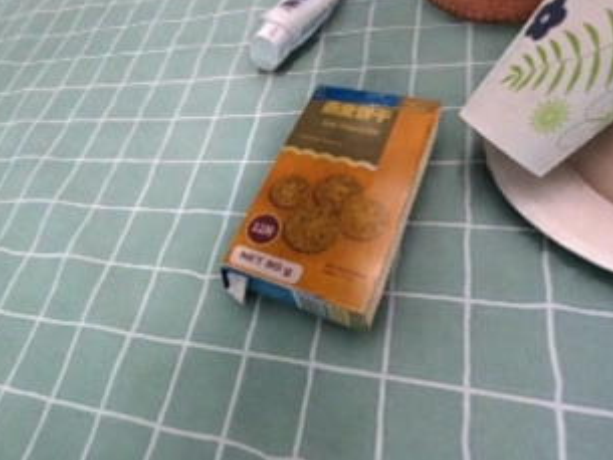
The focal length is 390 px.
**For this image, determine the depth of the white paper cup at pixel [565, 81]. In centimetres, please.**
18.7 centimetres

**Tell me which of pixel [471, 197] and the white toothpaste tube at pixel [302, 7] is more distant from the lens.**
The white toothpaste tube at pixel [302, 7]

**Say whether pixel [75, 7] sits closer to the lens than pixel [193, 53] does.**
No

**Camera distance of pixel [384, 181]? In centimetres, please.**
23.3 centimetres

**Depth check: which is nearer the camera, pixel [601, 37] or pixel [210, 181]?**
Pixel [601, 37]

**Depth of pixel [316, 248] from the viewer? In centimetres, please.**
21.8 centimetres

